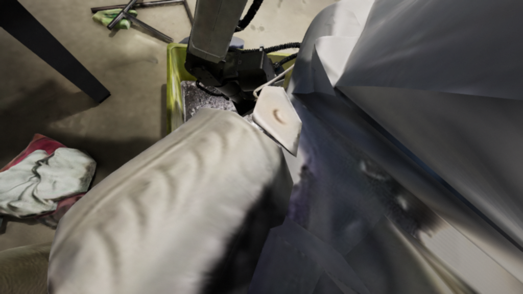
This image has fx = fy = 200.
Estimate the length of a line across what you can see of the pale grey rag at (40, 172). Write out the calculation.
Actual size ≈ 13.6 cm
Opposite edges: (34, 151), (53, 210)
Size in the image = √((53 − 34)² + (210 − 151)²) = 62 px
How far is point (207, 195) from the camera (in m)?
0.061
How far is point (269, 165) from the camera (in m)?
0.087
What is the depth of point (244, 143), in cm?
8.0
